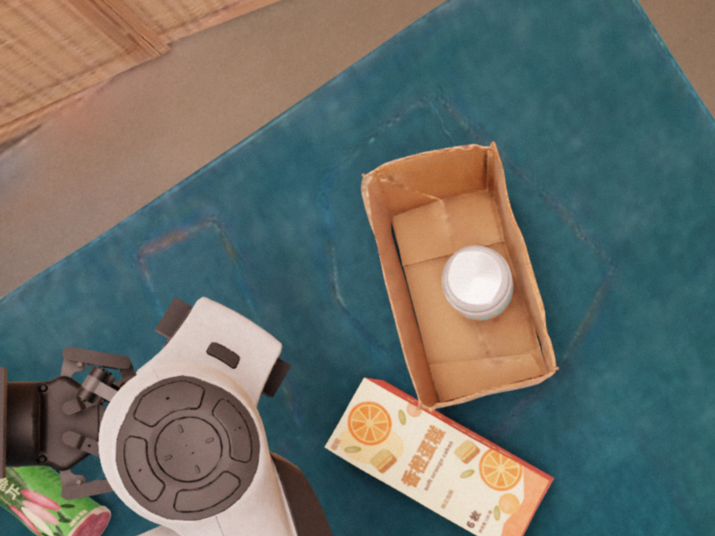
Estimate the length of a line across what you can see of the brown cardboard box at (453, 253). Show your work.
Actual size ≈ 27.0 cm
Endpoints: (427, 151), (489, 394)
Apparent size = √((489 - 427)² + (394 - 151)²) = 251 px
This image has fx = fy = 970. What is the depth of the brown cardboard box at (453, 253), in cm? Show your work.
Depth = focal length × actual size / apparent size = 970 × 27.0 / 251 = 104.3 cm
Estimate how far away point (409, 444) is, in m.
1.00
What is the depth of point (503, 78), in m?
1.07
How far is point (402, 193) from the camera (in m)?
1.01
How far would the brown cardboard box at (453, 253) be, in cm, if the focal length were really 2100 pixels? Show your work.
Depth = focal length × actual size / apparent size = 2100 × 27.0 / 251 = 225.9 cm
